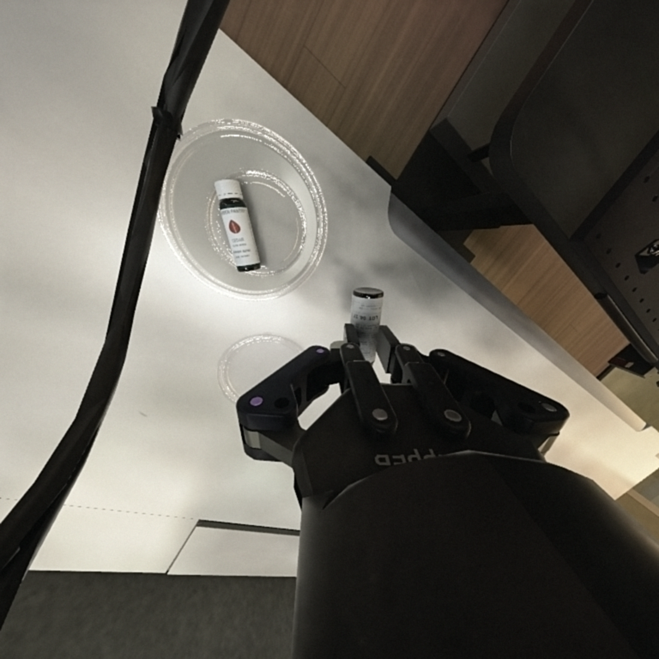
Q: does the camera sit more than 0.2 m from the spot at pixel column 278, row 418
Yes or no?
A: No
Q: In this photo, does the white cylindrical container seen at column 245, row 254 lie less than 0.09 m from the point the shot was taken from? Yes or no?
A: No
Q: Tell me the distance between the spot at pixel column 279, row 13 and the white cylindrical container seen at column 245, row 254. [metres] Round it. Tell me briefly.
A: About 0.98 m apart.
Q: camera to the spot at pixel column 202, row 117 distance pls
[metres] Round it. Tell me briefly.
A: That's 0.18 m.
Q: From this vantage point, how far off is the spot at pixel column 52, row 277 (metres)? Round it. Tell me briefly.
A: Approximately 0.21 m.
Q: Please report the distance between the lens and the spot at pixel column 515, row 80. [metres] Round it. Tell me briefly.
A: Looks like 0.65 m.
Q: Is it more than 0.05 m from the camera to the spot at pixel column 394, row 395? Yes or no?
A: Yes
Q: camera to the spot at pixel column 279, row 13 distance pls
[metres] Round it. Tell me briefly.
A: I'd estimate 0.64 m.
